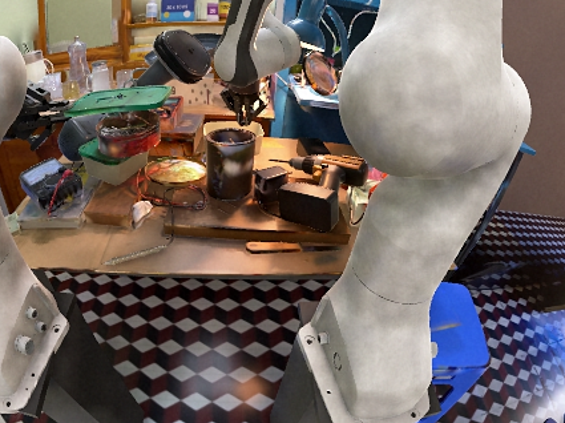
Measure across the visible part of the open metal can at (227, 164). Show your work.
Physical span ≈ 9.2 cm
Opposite edges: (206, 164), (253, 164)
Span in the image = 253 - 206 = 47 px
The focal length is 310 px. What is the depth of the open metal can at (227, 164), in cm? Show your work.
Depth = focal length × physical span / span in the image = 310 × 9.2 / 47 = 60.7 cm
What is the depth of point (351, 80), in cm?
16.9
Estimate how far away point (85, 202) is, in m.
0.570
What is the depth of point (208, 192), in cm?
63.5
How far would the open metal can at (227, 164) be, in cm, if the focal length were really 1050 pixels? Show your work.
Depth = focal length × physical span / span in the image = 1050 × 9.2 / 47 = 205.5 cm
